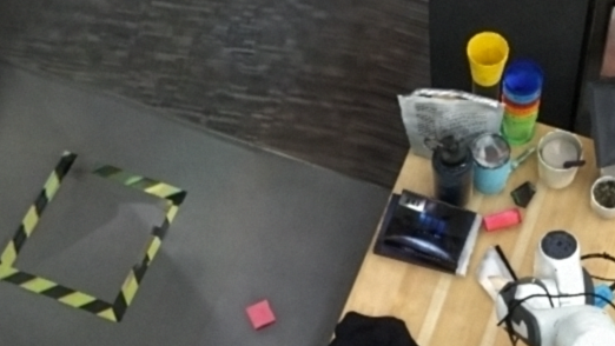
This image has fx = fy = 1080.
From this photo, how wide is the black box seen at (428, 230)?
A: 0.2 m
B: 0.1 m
A
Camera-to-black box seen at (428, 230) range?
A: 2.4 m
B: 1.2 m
A
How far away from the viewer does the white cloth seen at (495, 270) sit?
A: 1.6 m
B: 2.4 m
B
